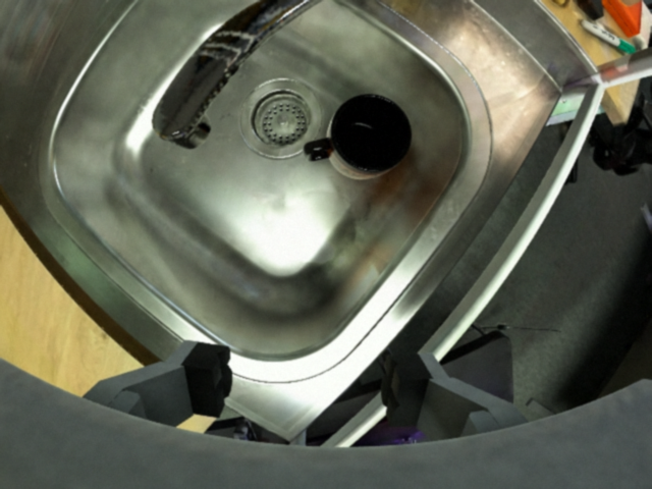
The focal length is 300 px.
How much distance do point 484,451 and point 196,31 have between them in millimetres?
513

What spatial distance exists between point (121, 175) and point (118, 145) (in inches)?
1.90

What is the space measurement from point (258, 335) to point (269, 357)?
0.145ft

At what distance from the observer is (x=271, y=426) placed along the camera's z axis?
0.298 m

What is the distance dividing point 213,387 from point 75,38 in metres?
0.435

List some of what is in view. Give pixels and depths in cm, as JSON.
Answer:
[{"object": "sink strainer", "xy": [285, 112], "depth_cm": 41.3}, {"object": "cup", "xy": [368, 124], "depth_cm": 38.8}]

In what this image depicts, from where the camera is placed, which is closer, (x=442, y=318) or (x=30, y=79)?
(x=30, y=79)

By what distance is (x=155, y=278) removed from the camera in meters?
0.283

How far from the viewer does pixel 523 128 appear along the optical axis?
9.93 inches

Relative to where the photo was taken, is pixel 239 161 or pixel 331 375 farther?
pixel 239 161

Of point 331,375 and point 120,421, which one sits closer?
point 120,421

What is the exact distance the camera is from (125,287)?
0.870 feet

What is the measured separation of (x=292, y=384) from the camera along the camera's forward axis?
288mm

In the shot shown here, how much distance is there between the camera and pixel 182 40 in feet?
1.099

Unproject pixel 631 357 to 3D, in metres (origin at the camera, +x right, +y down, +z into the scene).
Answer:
(1.632, 0.602, 0.920)

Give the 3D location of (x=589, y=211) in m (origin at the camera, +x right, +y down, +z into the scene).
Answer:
(1.472, -0.185, 1.214)

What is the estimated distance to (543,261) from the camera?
1.244m

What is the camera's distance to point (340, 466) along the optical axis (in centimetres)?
3.4
